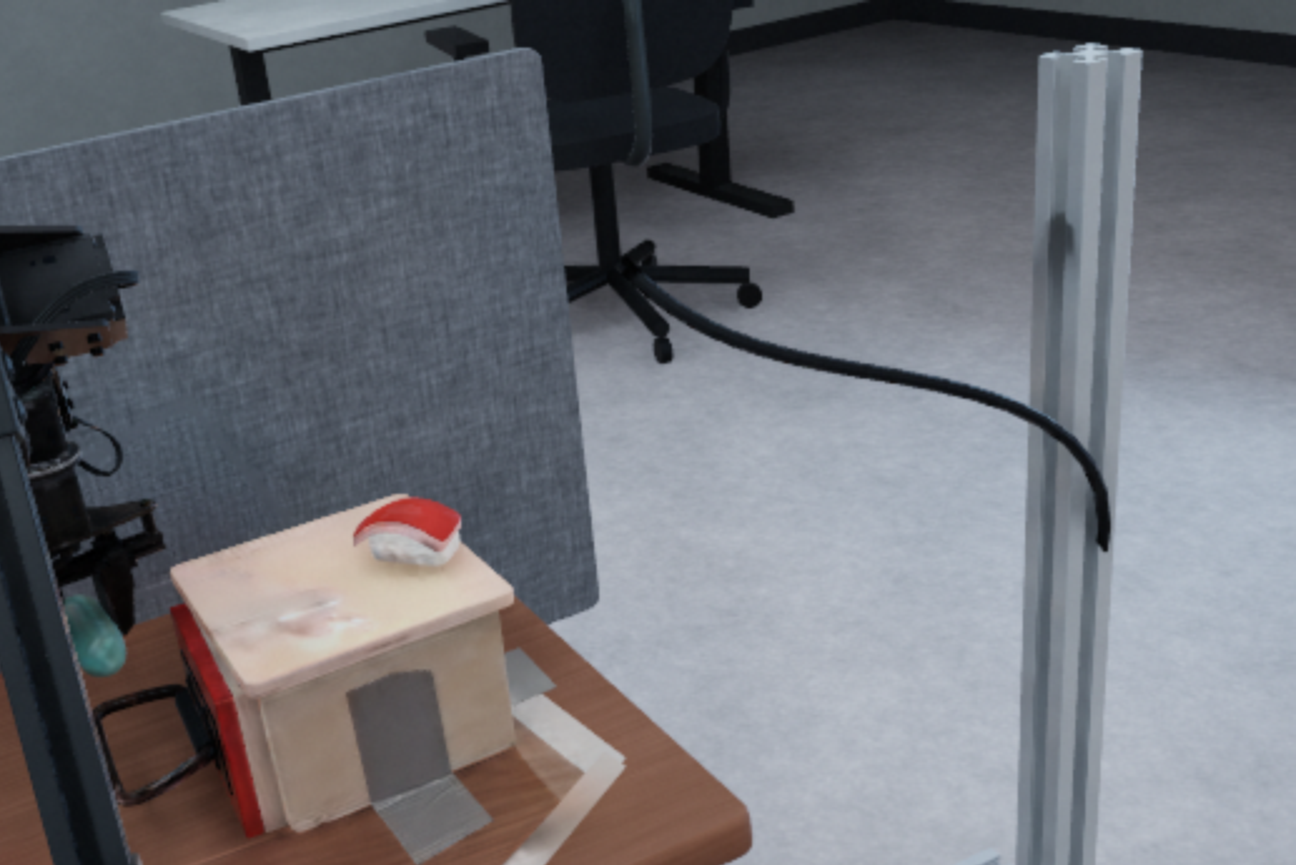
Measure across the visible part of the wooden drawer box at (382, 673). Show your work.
Physical span ≈ 13.8 cm
Opposite edges: (265, 729), (498, 619)
Span in pixels = sqrt((498 - 265)^2 + (729 - 619)^2) = 258 px
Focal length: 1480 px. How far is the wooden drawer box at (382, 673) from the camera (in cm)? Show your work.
Depth = focal length * physical span / span in pixels = 1480 * 13.8 / 258 = 79.2 cm
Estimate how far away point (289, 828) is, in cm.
80.2
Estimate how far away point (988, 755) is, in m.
1.862
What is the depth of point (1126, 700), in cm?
192.9
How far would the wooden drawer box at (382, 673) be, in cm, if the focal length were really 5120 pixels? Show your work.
Depth = focal length * physical span / span in pixels = 5120 * 13.8 / 258 = 273.9 cm
